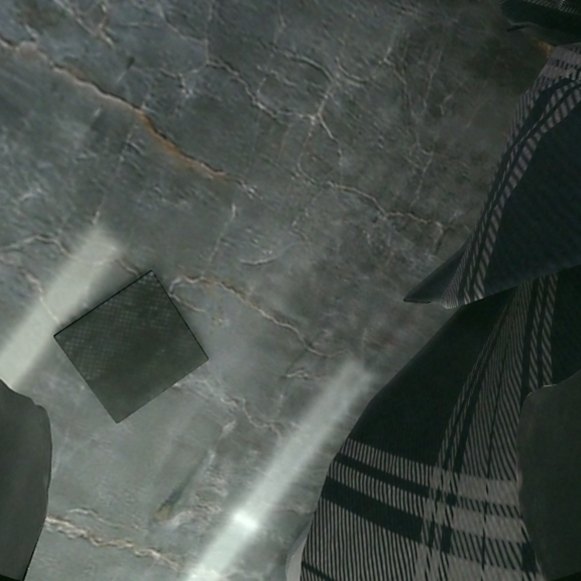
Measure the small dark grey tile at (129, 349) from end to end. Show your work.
Actual span ≈ 3.6 cm
Edges: (84, 380), (181, 314)
Apparent span = √((181 − 84)² + (380 − 314)²) = 117 px
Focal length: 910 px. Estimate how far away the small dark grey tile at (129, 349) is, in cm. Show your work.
Depth = focal length × actual span / apparent span = 910 × 3.6 / 117 = 28.0 cm
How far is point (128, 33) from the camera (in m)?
0.260
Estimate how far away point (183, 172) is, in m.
0.278
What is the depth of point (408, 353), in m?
0.330
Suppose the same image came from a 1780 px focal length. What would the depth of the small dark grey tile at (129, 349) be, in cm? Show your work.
Depth = focal length × actual span / apparent span = 1780 × 3.6 / 117 = 54.8 cm
